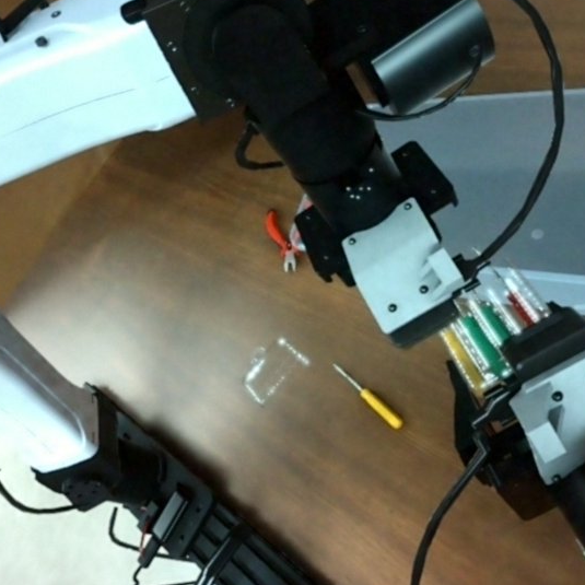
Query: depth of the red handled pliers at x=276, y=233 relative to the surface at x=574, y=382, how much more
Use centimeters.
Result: 46.2 cm.
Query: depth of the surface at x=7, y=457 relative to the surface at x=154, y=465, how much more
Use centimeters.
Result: 138.6 cm.
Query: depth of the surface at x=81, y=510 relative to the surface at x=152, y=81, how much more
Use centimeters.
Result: 30.1 cm.
